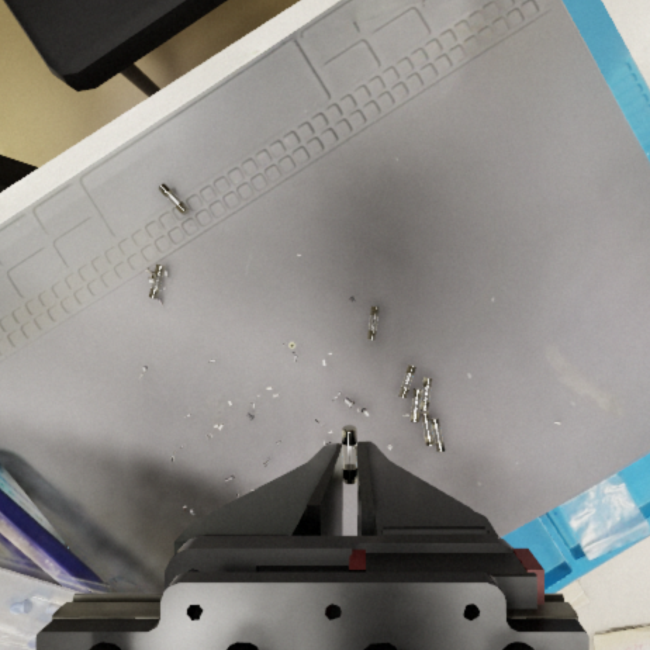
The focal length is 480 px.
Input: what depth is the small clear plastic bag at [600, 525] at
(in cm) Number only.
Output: 27.3
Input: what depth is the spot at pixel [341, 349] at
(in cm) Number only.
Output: 28.0
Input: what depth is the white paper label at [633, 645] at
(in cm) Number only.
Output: 28.7
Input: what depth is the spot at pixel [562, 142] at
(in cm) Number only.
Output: 25.9
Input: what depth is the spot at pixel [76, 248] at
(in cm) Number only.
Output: 28.6
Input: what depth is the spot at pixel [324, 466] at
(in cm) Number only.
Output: 13.4
